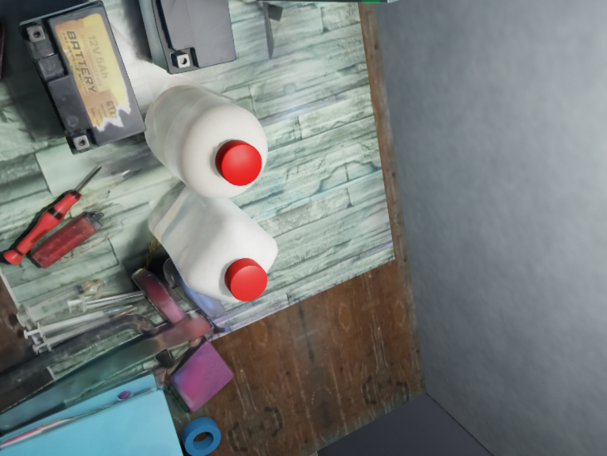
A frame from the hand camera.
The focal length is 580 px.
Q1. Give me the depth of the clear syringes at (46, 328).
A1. 62.5 cm

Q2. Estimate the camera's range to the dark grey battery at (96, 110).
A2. 50.0 cm

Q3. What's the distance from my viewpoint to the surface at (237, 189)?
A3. 48.6 cm

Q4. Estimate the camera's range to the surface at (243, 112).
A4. 48.2 cm

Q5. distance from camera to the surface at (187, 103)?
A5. 52.2 cm

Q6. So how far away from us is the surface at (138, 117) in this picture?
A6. 51.6 cm

